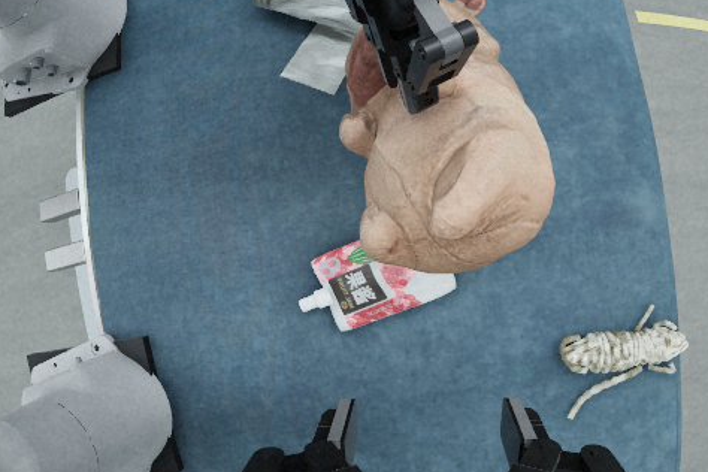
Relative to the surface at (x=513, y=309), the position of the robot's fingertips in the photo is lower.
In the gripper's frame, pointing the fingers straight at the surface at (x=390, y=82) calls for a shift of 0.022 meters left and 0.164 meters up.
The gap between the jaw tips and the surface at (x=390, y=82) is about 0.205 meters.
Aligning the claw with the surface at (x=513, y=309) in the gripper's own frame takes 0.101 meters right and 0.045 meters down.
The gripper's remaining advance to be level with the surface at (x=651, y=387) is 0.291 meters.
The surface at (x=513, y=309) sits 0.318 meters from the gripper's fingertips.
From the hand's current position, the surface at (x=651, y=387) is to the right.
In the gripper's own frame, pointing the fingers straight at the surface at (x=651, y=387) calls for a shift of 0.290 meters right and 0.147 meters down.
